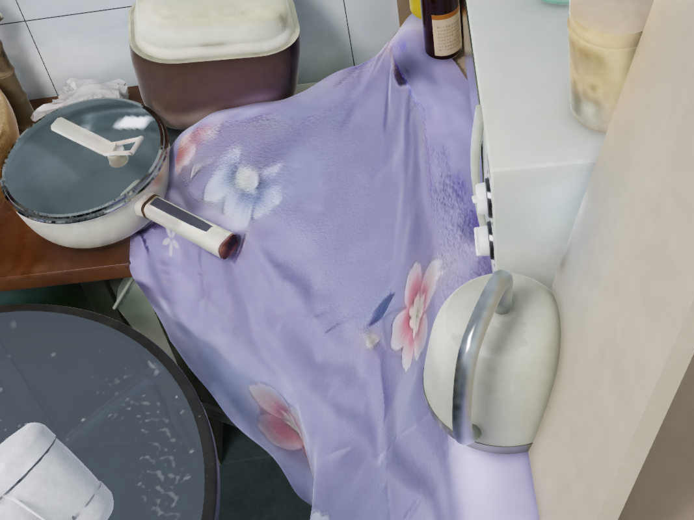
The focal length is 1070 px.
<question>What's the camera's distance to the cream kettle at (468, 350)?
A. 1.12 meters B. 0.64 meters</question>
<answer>A</answer>
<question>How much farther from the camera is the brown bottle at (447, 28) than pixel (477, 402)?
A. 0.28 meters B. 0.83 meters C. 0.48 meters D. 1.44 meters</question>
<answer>C</answer>
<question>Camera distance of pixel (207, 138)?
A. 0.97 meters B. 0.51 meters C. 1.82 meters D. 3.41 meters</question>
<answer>C</answer>
